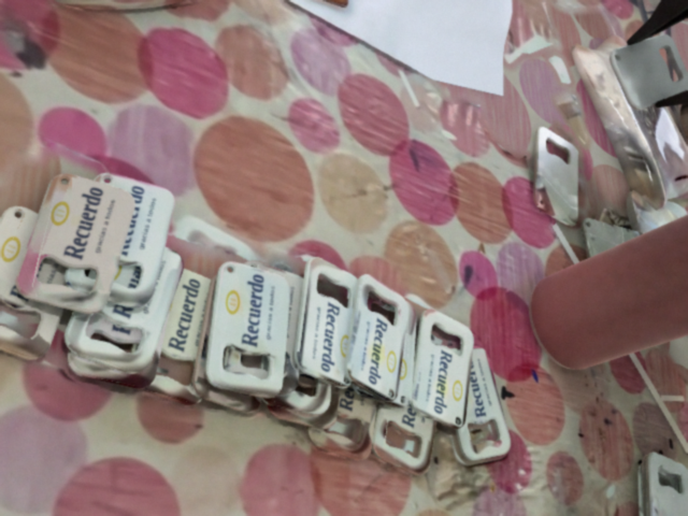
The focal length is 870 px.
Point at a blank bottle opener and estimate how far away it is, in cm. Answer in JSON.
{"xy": [638, 60], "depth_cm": 61.0}
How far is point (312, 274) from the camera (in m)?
0.519
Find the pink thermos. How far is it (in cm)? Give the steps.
Position in the image: (597, 289)
Opposite edges: (601, 252), (644, 349)
Span in the image = √((644 − 601)² + (349 − 252)²) = 106 px
Physical span ≈ 7.3 cm
Depth = focal length × physical span ÷ span in the image = 870 × 7.3 ÷ 106 = 59.9 cm
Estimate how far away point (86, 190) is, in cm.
46.2
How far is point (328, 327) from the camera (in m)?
0.515
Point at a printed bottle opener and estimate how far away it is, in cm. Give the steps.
Position in the image: (240, 295)
Opposite edges: (241, 393), (257, 267)
Span in the image = √((257 − 241)² + (393 − 267)²) = 127 px
Physical span ≈ 7.5 cm
Depth = focal length × physical span ÷ span in the image = 870 × 7.5 ÷ 127 = 51.4 cm
